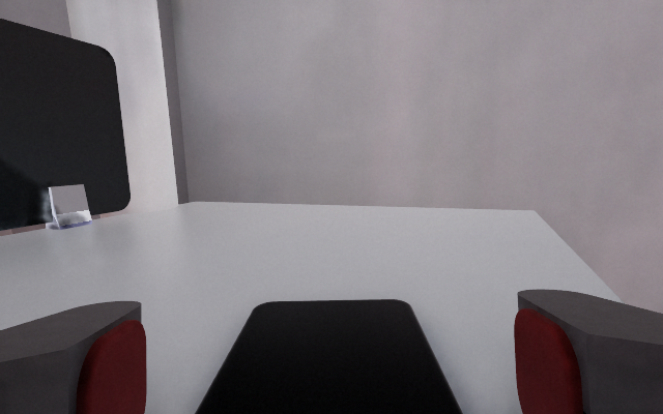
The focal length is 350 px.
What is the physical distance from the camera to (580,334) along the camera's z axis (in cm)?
6.8

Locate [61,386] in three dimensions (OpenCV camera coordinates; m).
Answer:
(-0.050, 0.033, 0.065)

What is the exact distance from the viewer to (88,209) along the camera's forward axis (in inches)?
19.27

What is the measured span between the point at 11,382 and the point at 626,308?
127 mm

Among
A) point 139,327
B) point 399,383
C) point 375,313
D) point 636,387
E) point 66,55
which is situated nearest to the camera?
point 636,387

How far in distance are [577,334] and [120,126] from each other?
62.0 centimetres

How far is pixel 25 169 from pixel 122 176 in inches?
5.03

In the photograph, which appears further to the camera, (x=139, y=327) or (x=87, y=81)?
(x=87, y=81)

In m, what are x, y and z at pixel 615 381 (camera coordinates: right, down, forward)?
(0.052, 0.032, 0.063)

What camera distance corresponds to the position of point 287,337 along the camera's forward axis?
5.78 inches

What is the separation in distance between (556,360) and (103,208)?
0.589 m

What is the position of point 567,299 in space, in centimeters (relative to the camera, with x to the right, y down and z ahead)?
(6.3, 2.5, 9.3)

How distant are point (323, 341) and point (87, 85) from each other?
21.17 inches

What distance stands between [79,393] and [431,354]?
109mm

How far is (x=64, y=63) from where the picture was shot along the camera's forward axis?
0.464 m

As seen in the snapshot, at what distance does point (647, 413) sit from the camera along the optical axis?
6.0 centimetres

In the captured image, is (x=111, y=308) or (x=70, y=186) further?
(x=70, y=186)

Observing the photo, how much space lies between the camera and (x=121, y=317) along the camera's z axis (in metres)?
0.088

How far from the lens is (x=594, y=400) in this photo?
2.57 inches

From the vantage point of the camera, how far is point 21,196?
0.423 meters

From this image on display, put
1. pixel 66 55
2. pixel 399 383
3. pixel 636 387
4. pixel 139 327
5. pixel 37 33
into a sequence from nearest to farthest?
pixel 636 387 < pixel 139 327 < pixel 399 383 < pixel 37 33 < pixel 66 55

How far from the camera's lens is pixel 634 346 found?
0.062 meters

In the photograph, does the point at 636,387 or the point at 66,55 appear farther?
the point at 66,55
